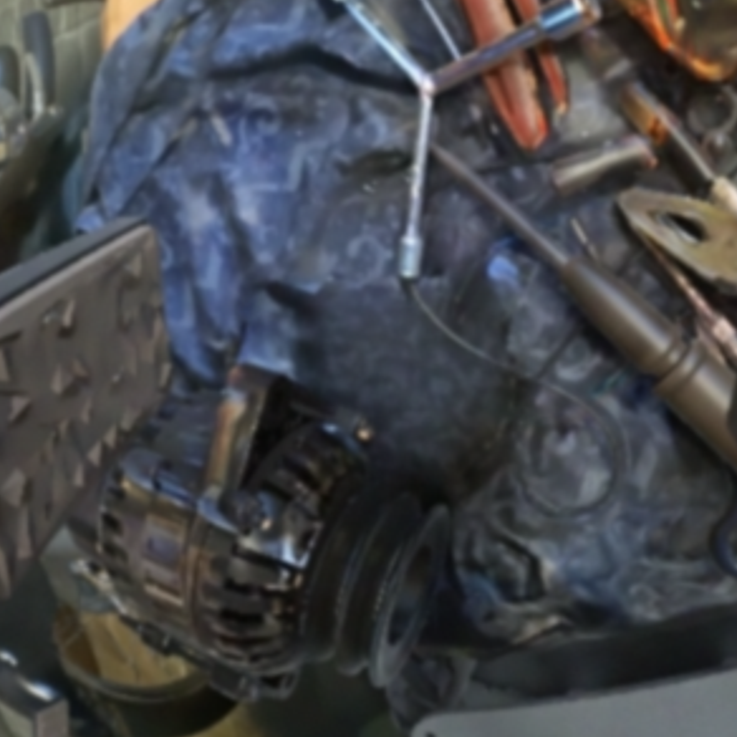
The alternator @ (210, 478) is at a depth of 252 mm.
Comparing the beige pliers @ (720, 253) with the spot at pixel (511, 594), the nearer to the camera is the beige pliers @ (720, 253).
The distance between the lens and the spot at pixel (730, 347) is 251 mm.
